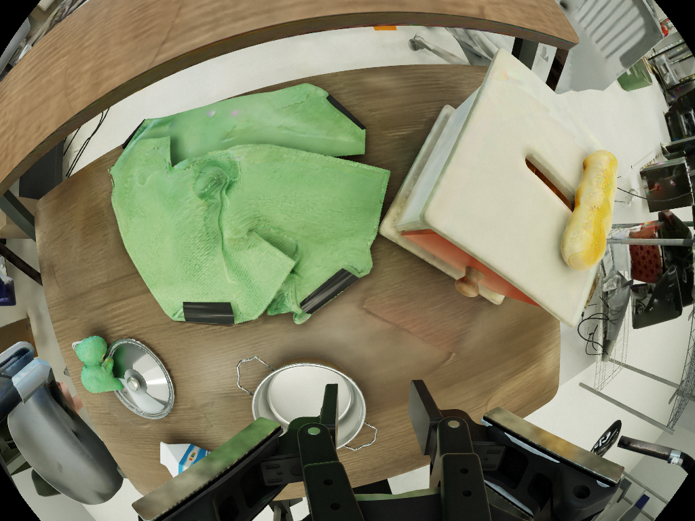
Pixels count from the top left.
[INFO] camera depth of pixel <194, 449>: 22.2 cm.
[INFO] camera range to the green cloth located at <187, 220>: 20.6 cm.
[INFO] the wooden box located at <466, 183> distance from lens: 13.5 cm.
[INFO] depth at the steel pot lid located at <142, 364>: 21.6 cm.
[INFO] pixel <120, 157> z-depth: 20.0 cm.
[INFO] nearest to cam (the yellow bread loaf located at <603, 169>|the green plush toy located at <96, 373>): The yellow bread loaf.
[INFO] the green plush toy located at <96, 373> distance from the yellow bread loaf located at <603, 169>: 48.0 cm.
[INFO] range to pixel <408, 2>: 10.9 cm.
